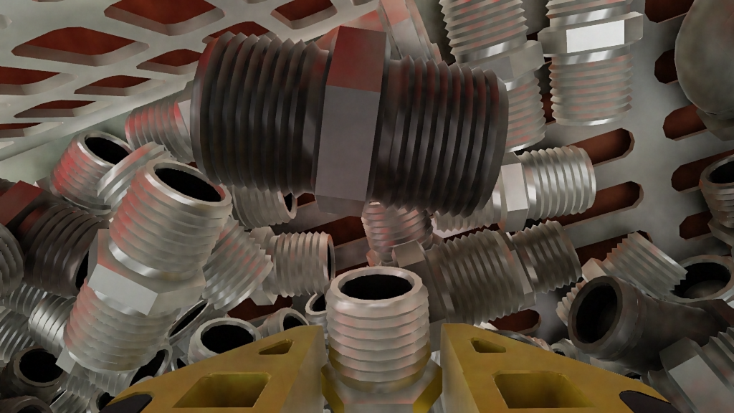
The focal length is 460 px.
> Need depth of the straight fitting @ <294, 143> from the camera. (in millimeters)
67 mm
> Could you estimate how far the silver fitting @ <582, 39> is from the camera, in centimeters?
10.8 cm
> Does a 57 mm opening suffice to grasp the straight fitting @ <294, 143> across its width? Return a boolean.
True
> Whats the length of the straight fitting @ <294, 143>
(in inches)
1.8 in
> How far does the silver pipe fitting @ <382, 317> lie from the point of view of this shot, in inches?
3.1 in
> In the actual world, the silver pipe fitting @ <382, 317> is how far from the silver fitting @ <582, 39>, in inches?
3.2 in
